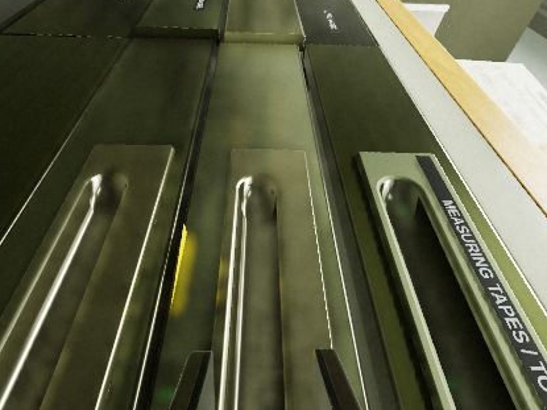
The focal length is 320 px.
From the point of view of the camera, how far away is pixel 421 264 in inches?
7.05

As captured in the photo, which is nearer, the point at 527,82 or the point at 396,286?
the point at 396,286

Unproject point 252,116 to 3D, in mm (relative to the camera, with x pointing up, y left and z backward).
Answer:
(69, 17, -245)

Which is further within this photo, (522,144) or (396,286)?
(522,144)

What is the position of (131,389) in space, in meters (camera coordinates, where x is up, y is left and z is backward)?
(-0.069, 0.054, -0.118)

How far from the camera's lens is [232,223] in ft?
0.556

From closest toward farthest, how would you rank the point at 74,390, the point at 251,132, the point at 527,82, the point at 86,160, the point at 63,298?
the point at 74,390, the point at 63,298, the point at 86,160, the point at 251,132, the point at 527,82

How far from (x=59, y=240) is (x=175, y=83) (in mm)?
167

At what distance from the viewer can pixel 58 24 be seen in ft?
1.120

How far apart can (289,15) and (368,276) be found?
0.336 m

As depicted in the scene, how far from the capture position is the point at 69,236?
165 mm

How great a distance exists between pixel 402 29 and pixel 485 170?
9.86 inches

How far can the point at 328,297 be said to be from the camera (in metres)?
0.151

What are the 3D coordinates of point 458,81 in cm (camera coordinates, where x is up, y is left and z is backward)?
(11.8, -17.4, -30.4)

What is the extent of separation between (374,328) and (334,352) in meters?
0.062

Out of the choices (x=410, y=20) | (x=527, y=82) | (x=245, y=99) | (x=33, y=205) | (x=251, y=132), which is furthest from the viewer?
(x=410, y=20)

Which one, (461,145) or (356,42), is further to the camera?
(356,42)

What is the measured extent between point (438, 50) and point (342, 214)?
0.880 feet

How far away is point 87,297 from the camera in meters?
0.136

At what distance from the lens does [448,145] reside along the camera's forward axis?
23.8 centimetres

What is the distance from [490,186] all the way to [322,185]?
0.366 feet

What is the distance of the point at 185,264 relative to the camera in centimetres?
15.8

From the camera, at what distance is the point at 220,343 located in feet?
0.424
